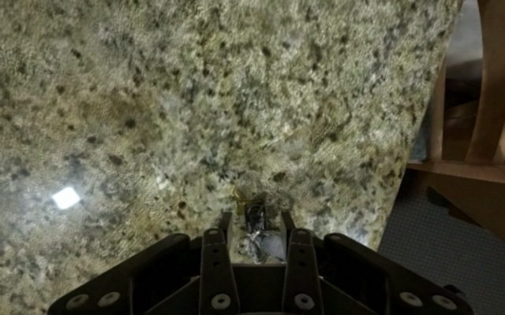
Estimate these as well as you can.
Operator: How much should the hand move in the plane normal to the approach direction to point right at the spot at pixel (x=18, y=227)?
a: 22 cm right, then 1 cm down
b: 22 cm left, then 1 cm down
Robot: b
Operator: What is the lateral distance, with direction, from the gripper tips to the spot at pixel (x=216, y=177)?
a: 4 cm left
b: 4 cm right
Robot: a
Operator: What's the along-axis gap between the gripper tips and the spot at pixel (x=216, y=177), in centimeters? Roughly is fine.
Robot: 2 cm.
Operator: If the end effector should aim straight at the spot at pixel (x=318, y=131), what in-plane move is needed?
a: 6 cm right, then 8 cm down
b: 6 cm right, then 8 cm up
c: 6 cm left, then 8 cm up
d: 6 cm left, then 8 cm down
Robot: b
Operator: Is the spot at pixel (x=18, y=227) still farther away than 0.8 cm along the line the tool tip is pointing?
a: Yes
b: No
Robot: a
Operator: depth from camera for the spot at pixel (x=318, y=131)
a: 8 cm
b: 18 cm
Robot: b
